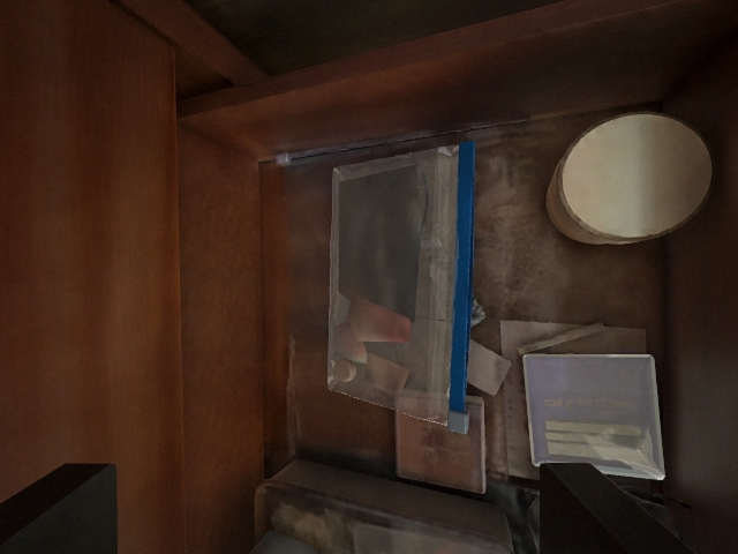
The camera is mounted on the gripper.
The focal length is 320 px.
<question>600 millimeters: is the clear zippered pouch at (x=404, y=312) farther than that from the camera?</question>
<answer>No.</answer>
<question>Taking depth into account, what's the distance between the surface at (x=75, y=343) and the surface at (x=429, y=508)? (in mm) Tell me briefly.</question>
<answer>roughly 247 millimeters</answer>
<question>Which of these two is further from the camera: the shallow rectangular container at (x=579, y=403), the short round container at (x=572, y=224)? Tell me briefly.</question>
<answer>the shallow rectangular container</answer>
<question>Can you see whether the surface at (x=25, y=329) or the surface at (x=159, y=401) is farther from the camera? Answer in a sentence.</question>
<answer>The surface at (x=159, y=401) is the more distant one.</answer>
<question>distance camera the thin flat rectangular sheet at (x=525, y=331)
(in mm) Tell me briefly.</question>
<answer>About 233 millimeters.</answer>
<question>What is the Euclidean distance between the clear zippered pouch at (x=404, y=312) and the surface at (x=159, y=401)? (in mm) Tell me briefly.</question>
<answer>About 158 millimeters apart.</answer>
<question>So how far away from us is the surface at (x=137, y=192) in this picture? (in mm) Tell me briefly.</question>
<answer>Roughly 165 millimeters.</answer>
